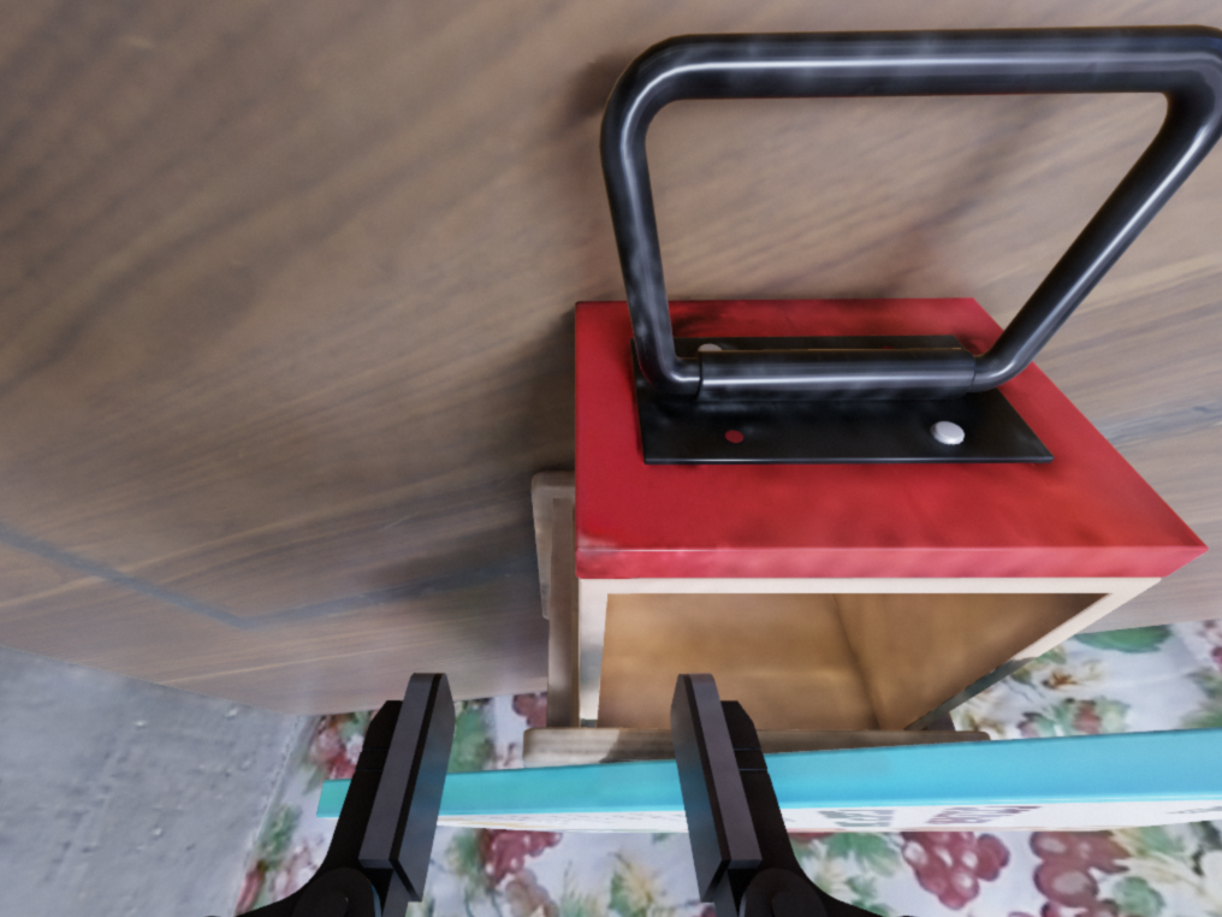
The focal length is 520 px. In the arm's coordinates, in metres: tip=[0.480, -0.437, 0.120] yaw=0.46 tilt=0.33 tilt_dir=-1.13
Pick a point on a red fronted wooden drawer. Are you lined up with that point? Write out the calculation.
Red fronted wooden drawer: at (859, 530)
Spot straight below the gripper: (567, 375)
Gap right in the picture ≈ 0.056 m
Gap up in the picture ≈ 0.039 m (as if seen from straight overhead; perspective puts the point's pixel below the landing spot)
Picture right, in the arm's axes = (cos(yaw), sin(yaw)) = (cos(0.46), sin(0.46)) = (0.896, 0.444)
Picture up, in the arm's axes = (-sin(yaw), cos(yaw)) = (-0.444, 0.896)
Move = gap right * picture right + gap up * picture up = 0.056 * (0.896, 0.444) + 0.039 * (-0.444, 0.896) = (0.033, 0.060) m
New position = tip + move = (0.480, -0.437) + (0.033, 0.060) = (0.513, -0.377) m
Distance to move = sqrt(0.033^2 + 0.060^2) = 0.068 m
Lined up (within 0.02 m)? 0.068 >= 0.02, so no
